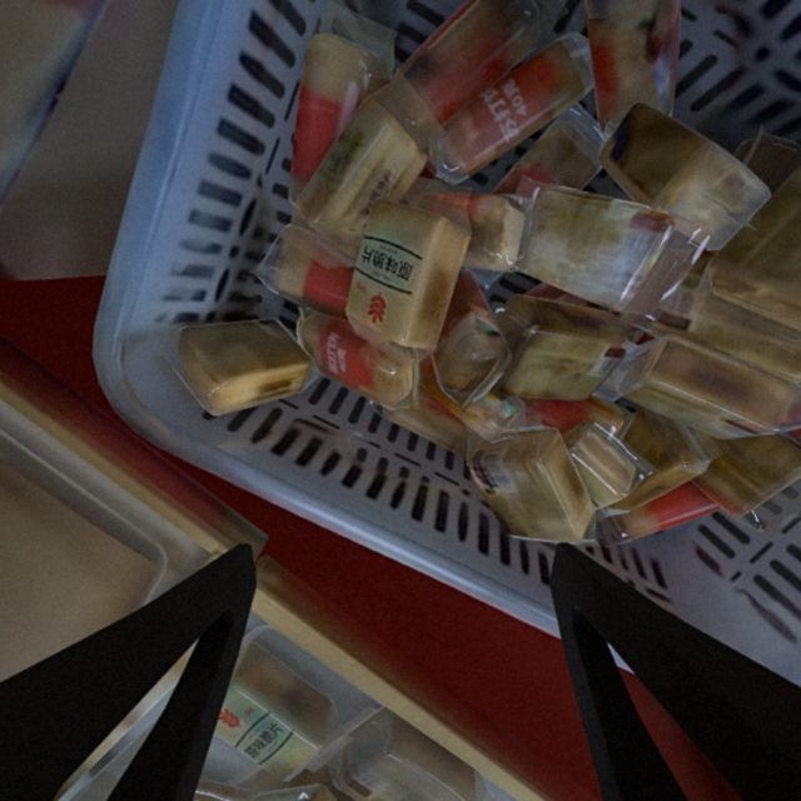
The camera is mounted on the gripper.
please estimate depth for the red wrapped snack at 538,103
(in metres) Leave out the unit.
0.225

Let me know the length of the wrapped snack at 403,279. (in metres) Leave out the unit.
0.092

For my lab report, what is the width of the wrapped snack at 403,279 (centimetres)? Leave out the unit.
5.7

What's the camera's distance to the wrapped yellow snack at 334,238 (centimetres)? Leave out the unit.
23.4

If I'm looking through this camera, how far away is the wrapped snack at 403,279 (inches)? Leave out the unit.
8.4

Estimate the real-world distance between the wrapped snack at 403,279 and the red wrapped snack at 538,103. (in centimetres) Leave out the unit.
12.0

